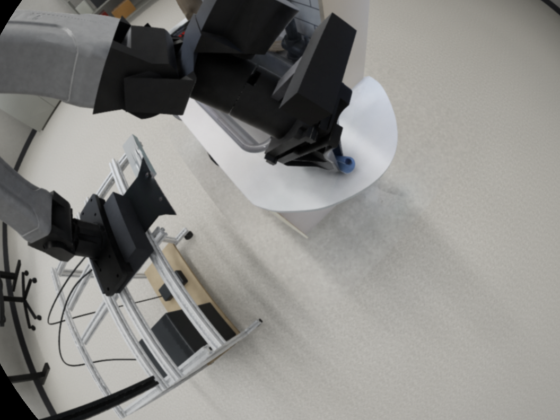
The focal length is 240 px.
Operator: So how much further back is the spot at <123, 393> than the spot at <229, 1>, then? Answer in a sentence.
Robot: It's 142 mm deeper.
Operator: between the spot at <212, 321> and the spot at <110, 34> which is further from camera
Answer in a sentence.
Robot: The farther one is the spot at <212, 321>.
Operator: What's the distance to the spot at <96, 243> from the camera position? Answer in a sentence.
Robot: I'd estimate 320 mm.
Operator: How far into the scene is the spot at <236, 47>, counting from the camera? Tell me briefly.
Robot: About 148 mm.
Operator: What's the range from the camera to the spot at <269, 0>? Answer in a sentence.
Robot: The depth is 117 mm.
